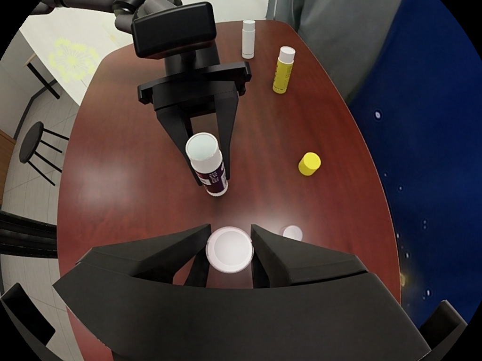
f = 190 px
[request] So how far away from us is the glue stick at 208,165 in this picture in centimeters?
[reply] About 12.8cm
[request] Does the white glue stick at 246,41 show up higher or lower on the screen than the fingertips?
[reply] Higher
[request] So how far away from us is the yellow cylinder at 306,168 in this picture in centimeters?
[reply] About 23.8cm
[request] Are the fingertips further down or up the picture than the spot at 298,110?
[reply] Down
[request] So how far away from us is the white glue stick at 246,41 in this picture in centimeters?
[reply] About 29.9cm
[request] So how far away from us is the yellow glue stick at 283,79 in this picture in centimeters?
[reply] About 27.1cm
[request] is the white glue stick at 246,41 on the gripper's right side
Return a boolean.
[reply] True
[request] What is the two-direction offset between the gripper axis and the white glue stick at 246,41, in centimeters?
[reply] Right by 1.8cm; up by 25.1cm
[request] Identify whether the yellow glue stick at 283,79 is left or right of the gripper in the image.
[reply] Right
